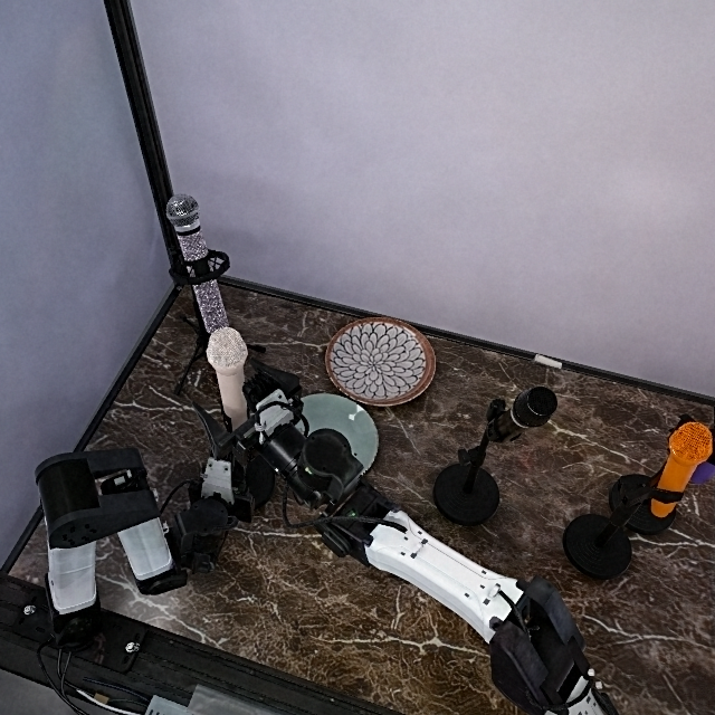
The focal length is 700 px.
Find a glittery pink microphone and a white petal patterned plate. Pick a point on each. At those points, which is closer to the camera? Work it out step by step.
Glittery pink microphone: at (186, 212), depth ≈ 104.6 cm
White petal patterned plate: at (397, 348), depth ≈ 142.2 cm
Depths: 104.6 < 142.2
Closer: glittery pink microphone
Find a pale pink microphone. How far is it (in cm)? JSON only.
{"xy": [230, 351], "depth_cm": 83.9}
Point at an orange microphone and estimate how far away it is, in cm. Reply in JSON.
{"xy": [684, 459], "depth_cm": 89.6}
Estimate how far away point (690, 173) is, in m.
1.03
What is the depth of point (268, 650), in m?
1.07
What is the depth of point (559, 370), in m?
1.40
